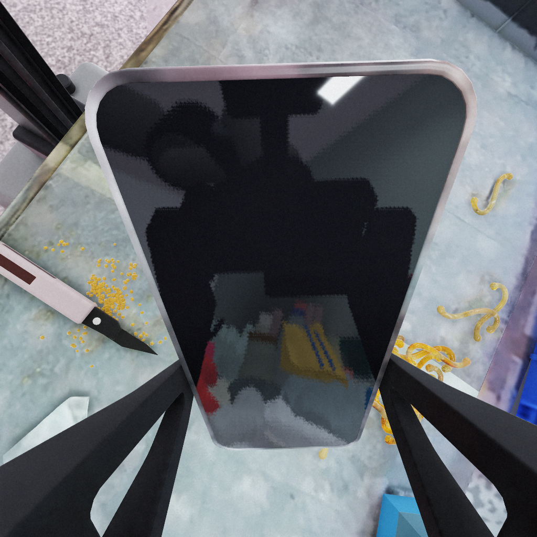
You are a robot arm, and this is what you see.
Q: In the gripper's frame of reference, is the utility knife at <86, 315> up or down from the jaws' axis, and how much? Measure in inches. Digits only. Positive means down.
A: 1.2
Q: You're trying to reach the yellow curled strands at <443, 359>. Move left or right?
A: right
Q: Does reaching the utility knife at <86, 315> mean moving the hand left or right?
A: left
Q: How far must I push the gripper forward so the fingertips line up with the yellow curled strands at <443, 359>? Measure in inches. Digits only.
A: 4.3
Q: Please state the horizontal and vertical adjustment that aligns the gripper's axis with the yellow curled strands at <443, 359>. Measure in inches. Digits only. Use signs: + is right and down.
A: (6.0, 3.6)
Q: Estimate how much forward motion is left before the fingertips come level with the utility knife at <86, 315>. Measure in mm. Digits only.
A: 80
